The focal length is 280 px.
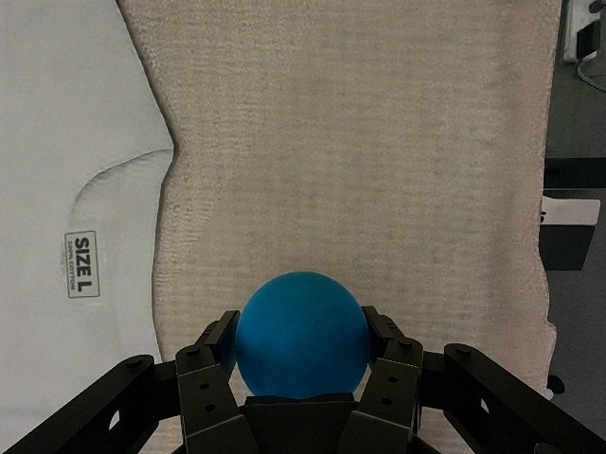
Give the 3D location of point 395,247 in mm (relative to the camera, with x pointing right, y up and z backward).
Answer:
(68, -15, -202)

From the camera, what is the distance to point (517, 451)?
0.226ft

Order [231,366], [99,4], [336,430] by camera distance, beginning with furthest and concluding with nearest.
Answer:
[99,4] > [231,366] > [336,430]

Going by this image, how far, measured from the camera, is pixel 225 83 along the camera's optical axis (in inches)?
7.55

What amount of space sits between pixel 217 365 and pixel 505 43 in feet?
0.841

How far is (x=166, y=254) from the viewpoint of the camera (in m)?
0.203

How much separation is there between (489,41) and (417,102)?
0.062 m

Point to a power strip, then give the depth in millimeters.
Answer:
[575, 34], 868 millimeters

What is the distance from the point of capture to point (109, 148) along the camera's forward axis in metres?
0.192

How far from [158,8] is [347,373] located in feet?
0.815

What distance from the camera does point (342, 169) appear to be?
197 millimetres

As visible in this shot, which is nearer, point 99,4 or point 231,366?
point 231,366

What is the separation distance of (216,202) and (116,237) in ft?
0.248

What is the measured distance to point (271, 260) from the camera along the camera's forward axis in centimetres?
20.3

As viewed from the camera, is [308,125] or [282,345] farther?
[308,125]

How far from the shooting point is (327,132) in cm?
19.5

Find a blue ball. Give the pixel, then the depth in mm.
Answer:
[291, 341], 104 mm

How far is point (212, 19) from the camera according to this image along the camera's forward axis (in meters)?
0.187

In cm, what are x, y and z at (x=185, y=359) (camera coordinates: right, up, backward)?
(-4.1, -4.7, -9.7)
